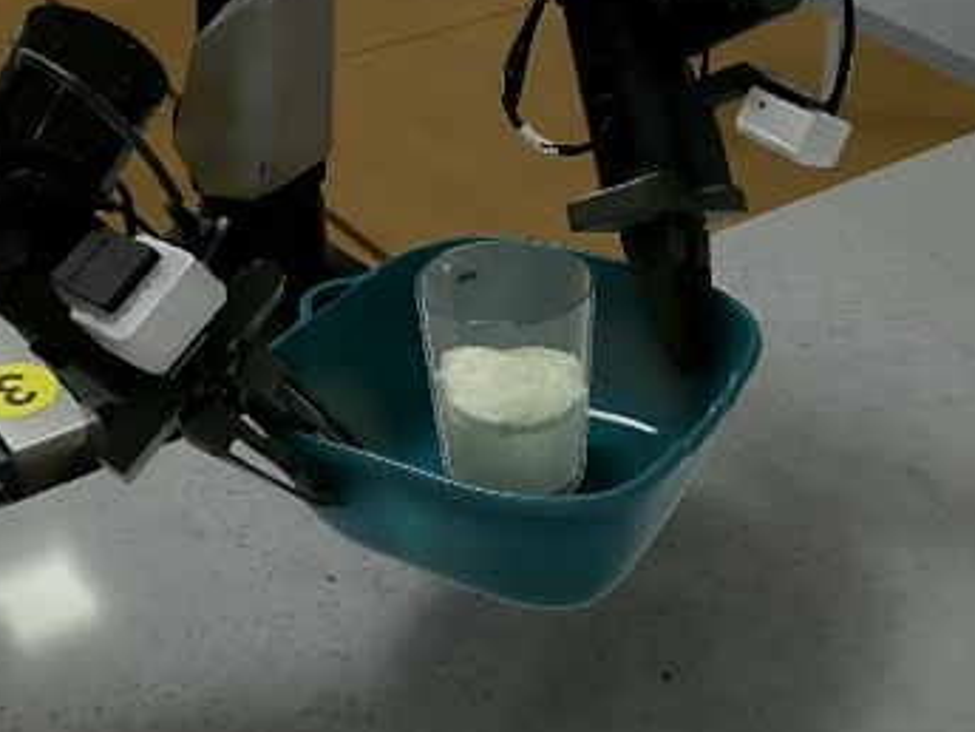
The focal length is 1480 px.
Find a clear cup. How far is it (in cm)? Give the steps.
Pixel: (497, 427)
Edges: (428, 367), (588, 367)
Span in the image = 588 - 428 = 160 px
True span ≈ 7.3 cm
Distance from the camera = focal length · true span / span in the image = 1480 · 7.3 / 160 = 67.5 cm
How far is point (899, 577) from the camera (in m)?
0.794
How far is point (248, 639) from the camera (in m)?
0.746
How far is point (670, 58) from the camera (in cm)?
73.9
